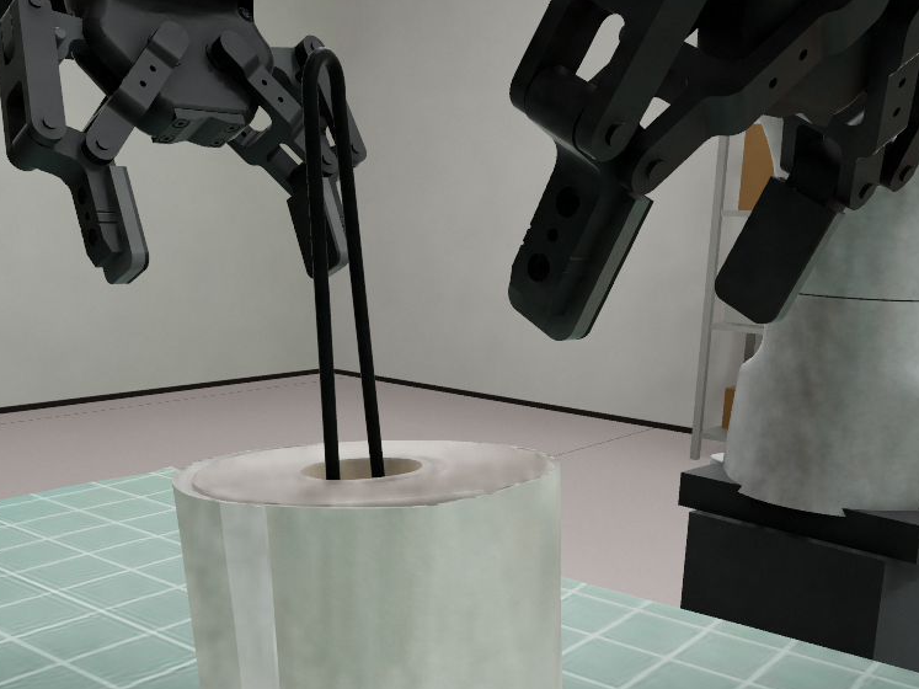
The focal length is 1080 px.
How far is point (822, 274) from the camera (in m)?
0.69
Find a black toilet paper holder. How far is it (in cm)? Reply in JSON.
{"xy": [316, 159], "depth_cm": 32.5}
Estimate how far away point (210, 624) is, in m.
0.33
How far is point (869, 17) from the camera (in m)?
0.23
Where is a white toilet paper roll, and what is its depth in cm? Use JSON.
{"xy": [423, 585], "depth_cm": 30.3}
